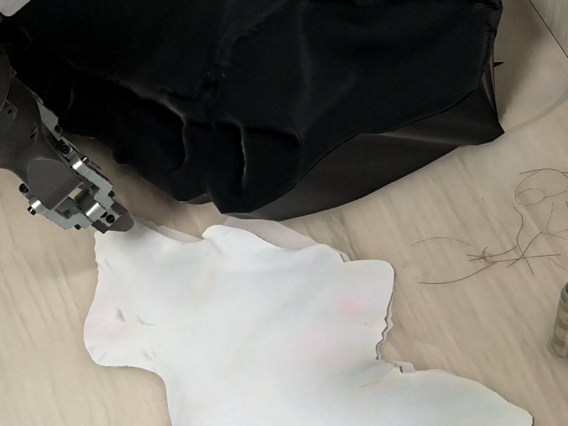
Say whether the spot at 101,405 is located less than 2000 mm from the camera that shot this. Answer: Yes.
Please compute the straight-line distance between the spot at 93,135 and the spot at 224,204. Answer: Roughly 108 mm.
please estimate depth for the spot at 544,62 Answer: Roughly 1236 mm.
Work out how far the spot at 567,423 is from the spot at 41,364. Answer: Roughly 306 mm.
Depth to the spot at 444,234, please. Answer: Roughly 1155 mm.
